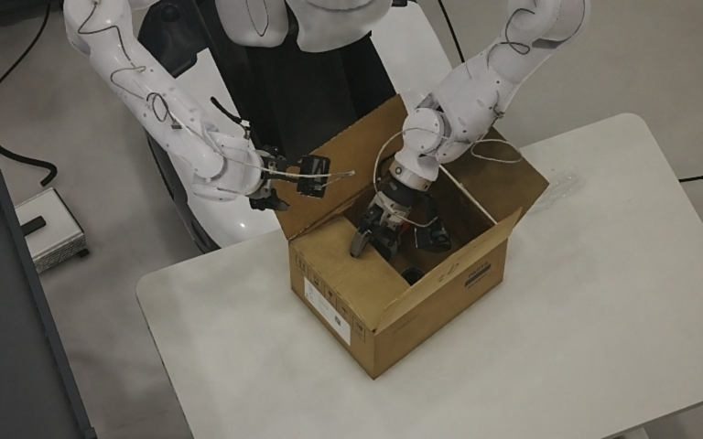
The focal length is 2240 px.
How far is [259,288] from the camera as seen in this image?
13.109 feet

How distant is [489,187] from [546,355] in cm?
31.3

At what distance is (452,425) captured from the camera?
3.853 metres

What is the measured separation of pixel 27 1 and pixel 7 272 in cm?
158.5

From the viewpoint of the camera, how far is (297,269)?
12.795 feet

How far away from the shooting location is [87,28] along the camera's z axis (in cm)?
347.4

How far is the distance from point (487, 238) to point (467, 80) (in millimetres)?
269

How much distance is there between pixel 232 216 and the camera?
4.373 metres

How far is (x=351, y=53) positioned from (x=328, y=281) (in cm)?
92.1

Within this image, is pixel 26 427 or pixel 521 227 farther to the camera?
pixel 521 227

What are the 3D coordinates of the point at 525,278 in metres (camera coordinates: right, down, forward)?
(0.312, 0.106, 4.008)

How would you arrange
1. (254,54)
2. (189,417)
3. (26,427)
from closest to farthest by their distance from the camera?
(26,427) < (189,417) < (254,54)

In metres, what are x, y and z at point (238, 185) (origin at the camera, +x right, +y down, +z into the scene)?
(-0.175, -0.053, 3.465)

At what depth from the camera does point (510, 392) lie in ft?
12.753

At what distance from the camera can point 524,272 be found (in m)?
4.015

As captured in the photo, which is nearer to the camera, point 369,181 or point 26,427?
point 26,427

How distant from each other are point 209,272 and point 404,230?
0.357 m

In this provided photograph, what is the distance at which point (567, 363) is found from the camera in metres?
3.918

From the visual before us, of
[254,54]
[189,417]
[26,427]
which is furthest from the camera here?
[254,54]

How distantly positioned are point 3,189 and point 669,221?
4.131ft

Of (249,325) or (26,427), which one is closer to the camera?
(26,427)

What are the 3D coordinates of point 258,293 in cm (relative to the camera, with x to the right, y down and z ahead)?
(-16.6, 13.1, 399.1)

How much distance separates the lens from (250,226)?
171.81 inches
